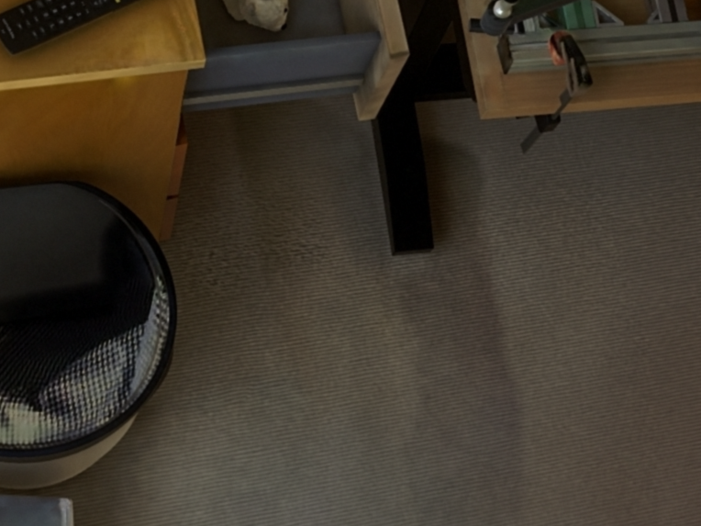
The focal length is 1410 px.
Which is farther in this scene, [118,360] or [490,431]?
[490,431]

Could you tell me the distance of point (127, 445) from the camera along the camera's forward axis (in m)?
2.245

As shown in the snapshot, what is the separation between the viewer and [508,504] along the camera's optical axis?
232.8cm

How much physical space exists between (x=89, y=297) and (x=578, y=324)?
93.4cm

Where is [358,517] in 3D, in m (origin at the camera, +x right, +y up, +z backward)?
(0.013, -0.409, -2.279)

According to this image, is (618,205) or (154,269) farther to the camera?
(618,205)

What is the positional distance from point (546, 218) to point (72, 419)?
99.8 centimetres

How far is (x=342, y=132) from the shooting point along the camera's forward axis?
8.061 feet

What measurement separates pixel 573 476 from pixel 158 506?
27.04 inches

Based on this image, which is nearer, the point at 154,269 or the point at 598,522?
the point at 154,269

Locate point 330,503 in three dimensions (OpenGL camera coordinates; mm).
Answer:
(-32, -386, -2277)

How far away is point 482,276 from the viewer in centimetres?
242.9

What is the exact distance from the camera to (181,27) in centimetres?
161.5

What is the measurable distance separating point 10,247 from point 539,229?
39.19 inches

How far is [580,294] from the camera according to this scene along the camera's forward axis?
245.3 centimetres

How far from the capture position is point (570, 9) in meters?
1.730

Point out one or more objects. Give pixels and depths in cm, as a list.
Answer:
- black tv remote (49, 26): 156.0 cm

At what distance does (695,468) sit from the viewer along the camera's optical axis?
2402 mm
